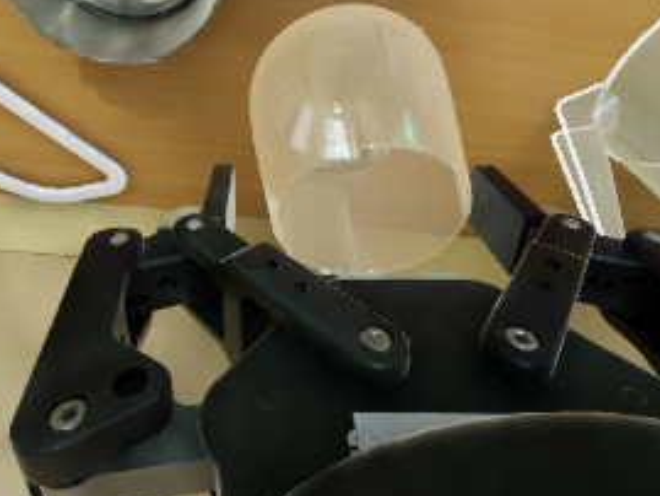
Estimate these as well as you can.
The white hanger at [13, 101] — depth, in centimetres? Approximately 20.9 cm.
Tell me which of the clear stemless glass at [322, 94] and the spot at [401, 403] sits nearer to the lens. The spot at [401, 403], it seems.
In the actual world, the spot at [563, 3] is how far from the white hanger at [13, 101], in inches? About 11.3 in apart.
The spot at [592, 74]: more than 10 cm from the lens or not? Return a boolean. True
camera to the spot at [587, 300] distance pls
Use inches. Close to 5.3 in.
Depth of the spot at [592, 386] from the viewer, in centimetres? 8.7 cm or so.
